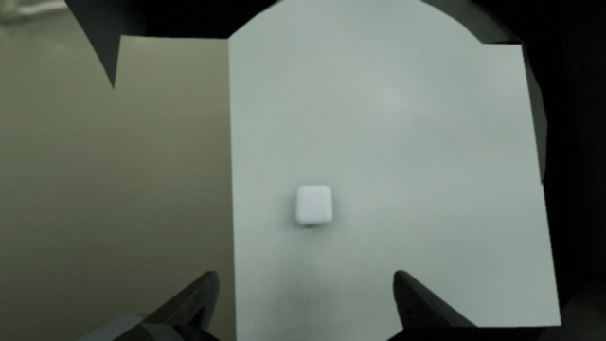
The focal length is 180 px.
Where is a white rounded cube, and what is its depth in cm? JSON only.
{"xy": [311, 212], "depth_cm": 14.6}
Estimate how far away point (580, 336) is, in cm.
1.1
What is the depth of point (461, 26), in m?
0.27
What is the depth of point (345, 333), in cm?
15.5
